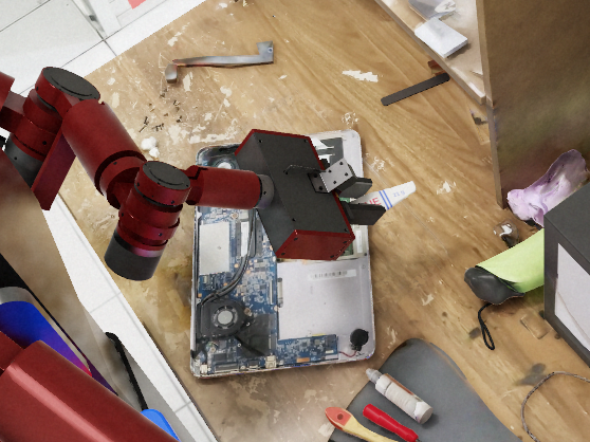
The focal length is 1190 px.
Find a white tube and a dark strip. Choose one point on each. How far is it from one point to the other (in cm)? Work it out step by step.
White tube: at (392, 386), depth ≈ 139.6 cm
Dark strip: at (408, 93), depth ≈ 163.8 cm
Difference in the image plane ≈ 37.0 cm
Depth difference = 163.8 − 139.6 = 24.2 cm
Straight-line distance = √(difference in the image plane² + depth difference²) = √(37.0² + 24.2²) = 44.2 cm
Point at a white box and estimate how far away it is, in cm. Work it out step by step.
Position in the image: (447, 36)
Edge pixels: (432, 48), (449, 27)
Size in the image = √((449 − 432)² + (48 − 27)²) = 27 px
Actual size ≈ 3.3 cm
Distance = focal length × actual size / size in the image = 1190 × 3.3 / 27 = 145.4 cm
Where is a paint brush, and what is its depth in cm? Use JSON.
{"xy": [353, 426], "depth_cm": 139.4}
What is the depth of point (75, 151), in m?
1.34
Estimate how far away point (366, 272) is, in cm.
150.4
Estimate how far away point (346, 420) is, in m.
1.40
